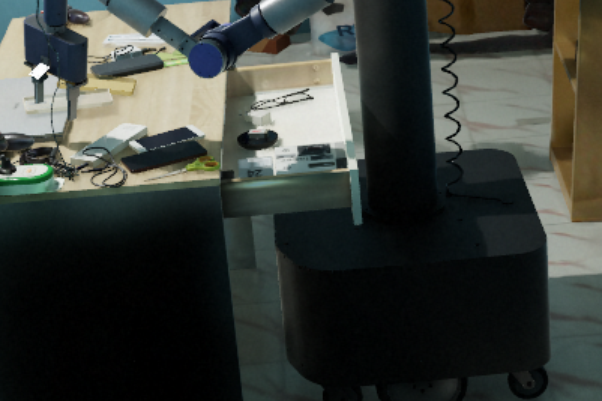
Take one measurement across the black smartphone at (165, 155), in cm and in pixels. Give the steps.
Real span: about 16.2 cm
Edges: (124, 166), (203, 147)
Apparent span = sqrt((203 - 124)^2 + (166 - 147)^2) = 81 px
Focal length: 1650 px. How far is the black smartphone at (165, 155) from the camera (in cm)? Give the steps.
Distance = focal length * real span / apparent span = 1650 * 16.2 / 81 = 330.0 cm
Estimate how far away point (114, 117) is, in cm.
347.3
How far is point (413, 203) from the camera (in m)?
3.65
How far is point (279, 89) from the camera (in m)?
3.78
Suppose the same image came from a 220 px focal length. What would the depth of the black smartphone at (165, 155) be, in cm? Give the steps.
Distance = focal length * real span / apparent span = 220 * 16.2 / 81 = 44.0 cm
